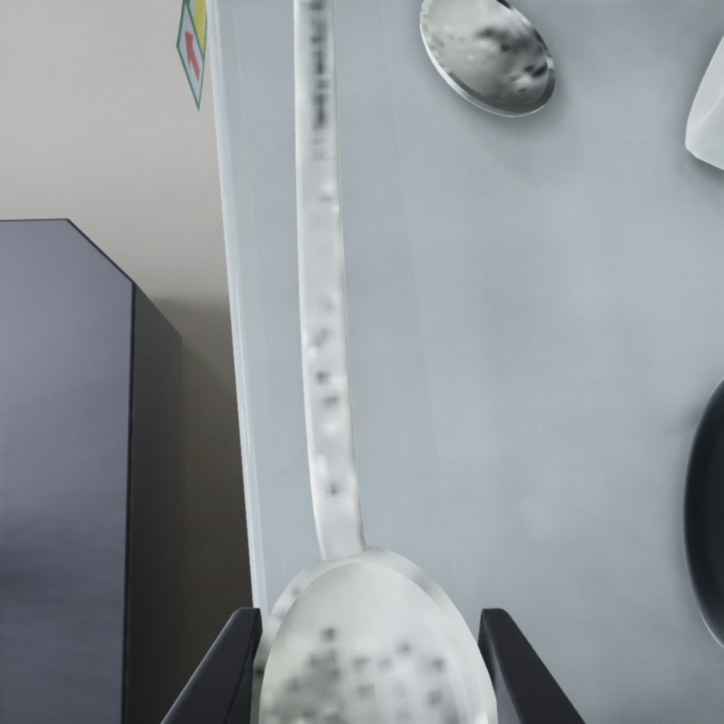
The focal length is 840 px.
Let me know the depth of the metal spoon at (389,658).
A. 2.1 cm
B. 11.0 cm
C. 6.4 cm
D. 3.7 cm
B
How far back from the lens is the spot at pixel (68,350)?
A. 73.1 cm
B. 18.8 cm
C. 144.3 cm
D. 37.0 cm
A
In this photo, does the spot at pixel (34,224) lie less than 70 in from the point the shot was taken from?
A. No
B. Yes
B
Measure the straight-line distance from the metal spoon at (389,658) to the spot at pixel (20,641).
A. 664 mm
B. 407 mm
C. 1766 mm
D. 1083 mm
A
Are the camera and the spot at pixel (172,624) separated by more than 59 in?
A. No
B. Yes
A
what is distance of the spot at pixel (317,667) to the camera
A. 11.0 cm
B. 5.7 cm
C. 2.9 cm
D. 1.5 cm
A
